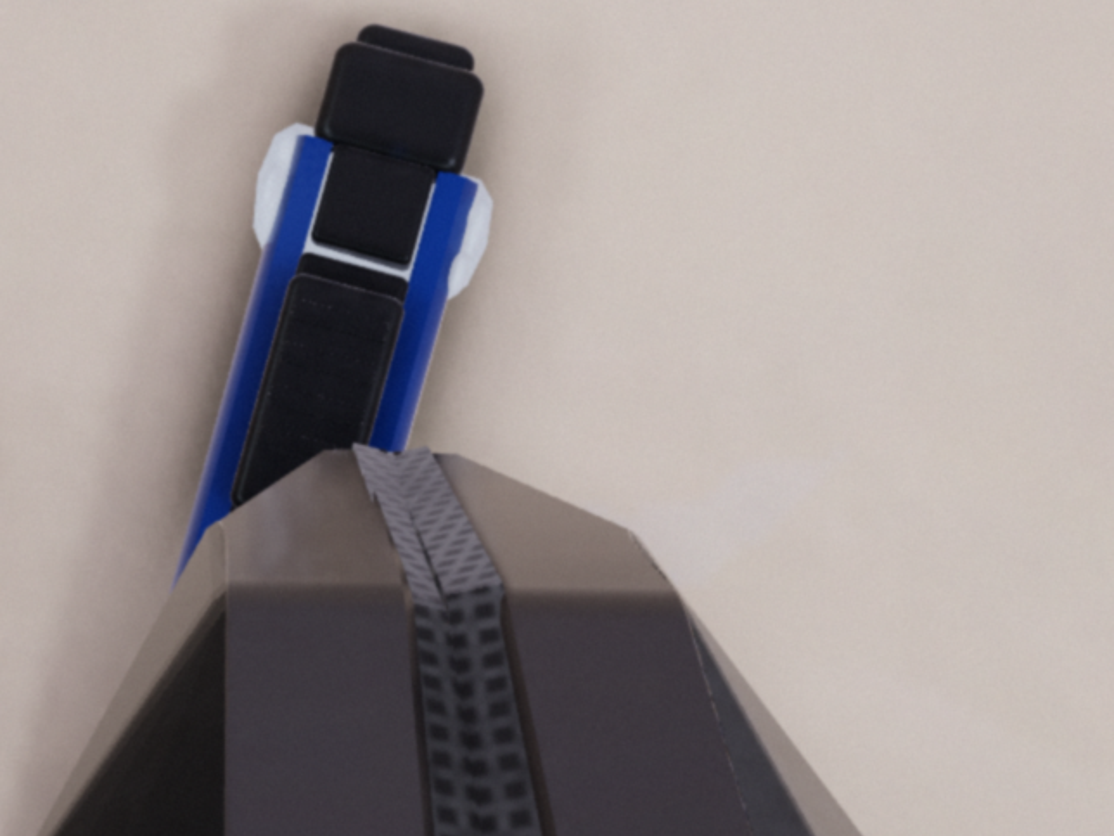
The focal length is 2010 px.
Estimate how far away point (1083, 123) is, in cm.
15.3
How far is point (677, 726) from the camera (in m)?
0.070
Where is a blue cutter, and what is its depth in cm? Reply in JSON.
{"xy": [390, 168], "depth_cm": 14.2}
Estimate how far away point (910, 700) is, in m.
0.150
